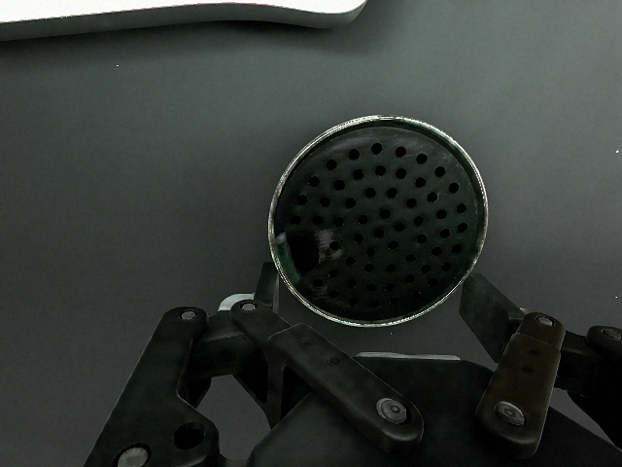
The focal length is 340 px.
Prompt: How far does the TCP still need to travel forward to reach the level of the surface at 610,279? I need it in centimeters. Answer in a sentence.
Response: I'd say 1.5 centimetres.

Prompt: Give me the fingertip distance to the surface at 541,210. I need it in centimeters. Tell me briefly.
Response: Around 9.7 centimetres to the surface at 541,210.

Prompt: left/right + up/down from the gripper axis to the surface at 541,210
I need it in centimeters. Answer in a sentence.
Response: It's 9.2 centimetres right and 2.9 centimetres up.

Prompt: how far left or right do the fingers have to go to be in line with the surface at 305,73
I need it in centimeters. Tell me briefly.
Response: Should be 3.0 centimetres left.

